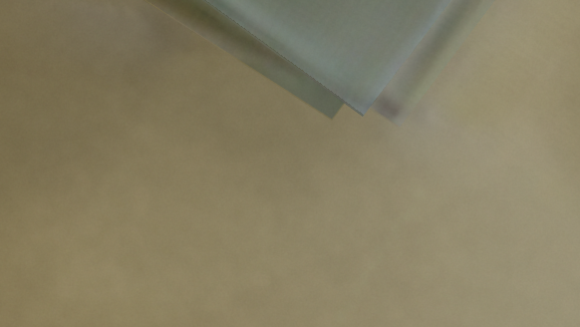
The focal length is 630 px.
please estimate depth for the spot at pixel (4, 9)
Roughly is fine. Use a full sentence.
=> From where the picture was taken, the spot at pixel (4, 9) is about 16 cm away.
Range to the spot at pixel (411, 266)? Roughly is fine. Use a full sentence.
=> The photo places the spot at pixel (411, 266) at a depth of 15 cm.
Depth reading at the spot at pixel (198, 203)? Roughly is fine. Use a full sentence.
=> Judging by eye, the spot at pixel (198, 203) is 16 cm from the camera.
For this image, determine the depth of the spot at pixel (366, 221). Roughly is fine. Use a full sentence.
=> In this image, the depth of the spot at pixel (366, 221) is roughly 15 cm.
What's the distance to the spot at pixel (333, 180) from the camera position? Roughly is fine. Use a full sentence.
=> The range from the camera to the spot at pixel (333, 180) is 15 cm.
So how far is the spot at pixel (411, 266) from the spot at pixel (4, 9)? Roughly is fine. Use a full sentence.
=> Taking depth into account, the spot at pixel (411, 266) and the spot at pixel (4, 9) are 12 cm apart.
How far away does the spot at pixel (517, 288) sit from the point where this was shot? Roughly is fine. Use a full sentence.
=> The distance between the lens and the spot at pixel (517, 288) is 15 cm.
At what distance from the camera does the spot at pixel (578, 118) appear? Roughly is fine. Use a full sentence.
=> Judging by eye, the spot at pixel (578, 118) is 15 cm from the camera.
